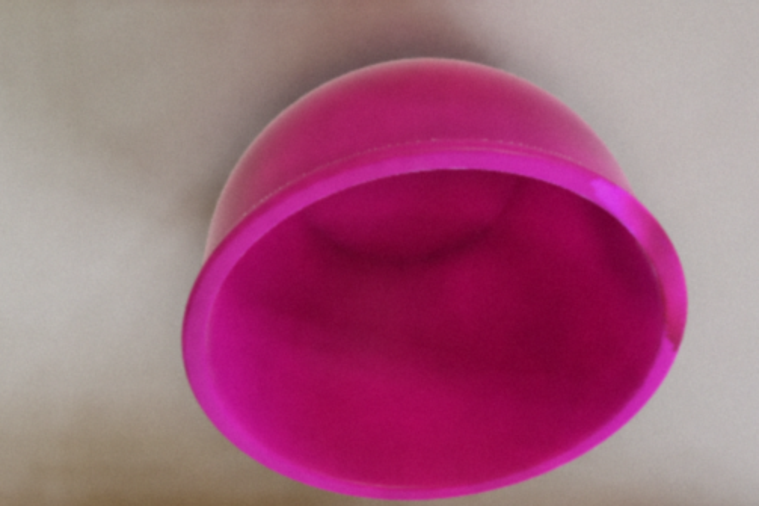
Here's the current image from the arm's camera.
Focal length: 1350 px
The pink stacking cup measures 6 cm across.
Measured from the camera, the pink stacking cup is 19 cm away.
